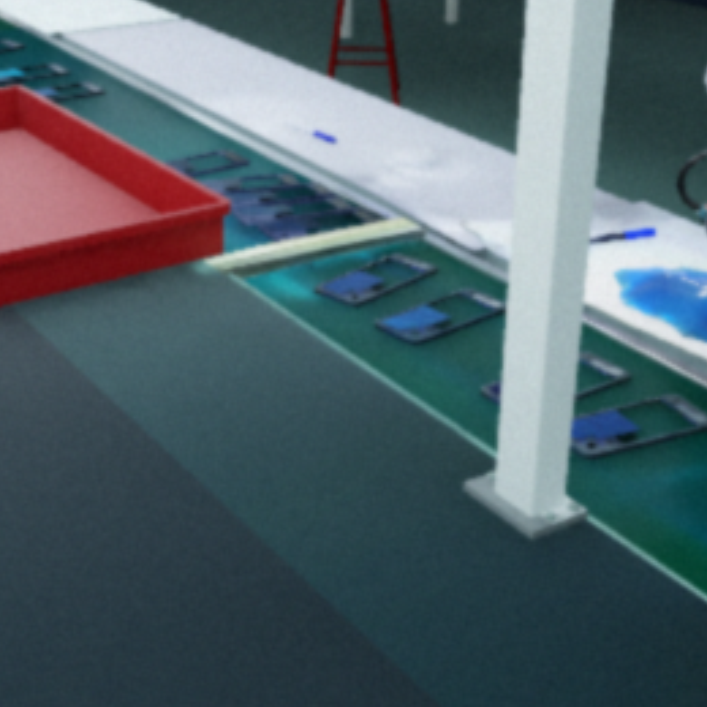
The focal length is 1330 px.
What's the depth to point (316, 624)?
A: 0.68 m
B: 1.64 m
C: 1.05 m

C

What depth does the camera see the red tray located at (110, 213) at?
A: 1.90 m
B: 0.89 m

A

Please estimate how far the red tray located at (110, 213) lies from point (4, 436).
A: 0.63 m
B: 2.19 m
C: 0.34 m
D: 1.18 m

A

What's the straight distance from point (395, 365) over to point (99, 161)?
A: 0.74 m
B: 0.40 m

A

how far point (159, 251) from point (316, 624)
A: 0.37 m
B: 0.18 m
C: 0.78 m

C

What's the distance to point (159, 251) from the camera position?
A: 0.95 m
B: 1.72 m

B

